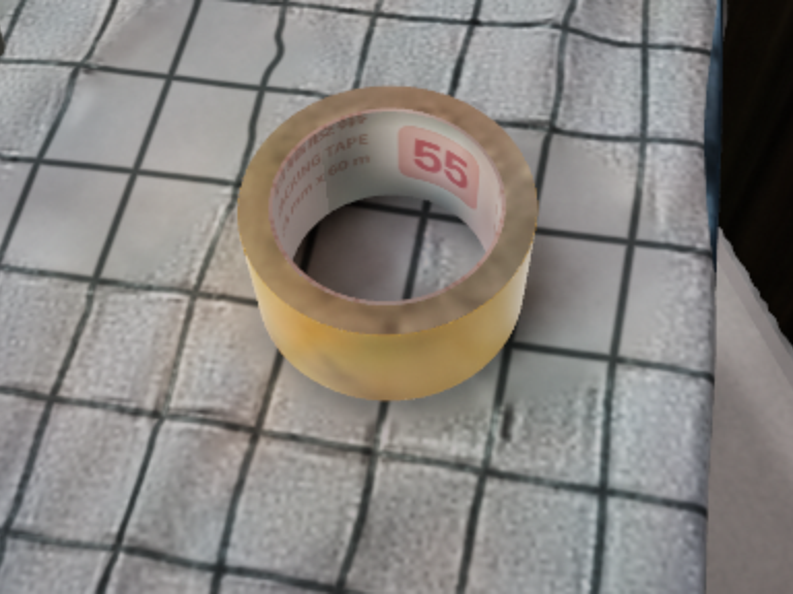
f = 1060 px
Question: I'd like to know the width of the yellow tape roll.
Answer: 3.5 inches.

